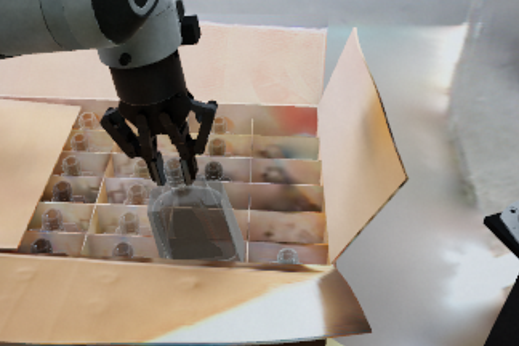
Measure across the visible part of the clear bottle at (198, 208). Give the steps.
Actual size ≈ 10.4 cm
Edge pixels: (147, 207), (232, 210)
Size in pixels = √((232 − 147)² + (210 − 207)²) = 85 px
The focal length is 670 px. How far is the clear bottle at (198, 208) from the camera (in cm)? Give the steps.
Depth = focal length × actual size / size in pixels = 670 × 10.4 / 85 = 82.0 cm
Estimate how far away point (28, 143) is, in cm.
103.6
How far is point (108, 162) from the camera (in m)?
1.024
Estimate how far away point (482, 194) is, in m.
2.075
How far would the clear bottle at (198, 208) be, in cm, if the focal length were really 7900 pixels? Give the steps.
Depth = focal length × actual size / size in pixels = 7900 × 10.4 / 85 = 966.6 cm
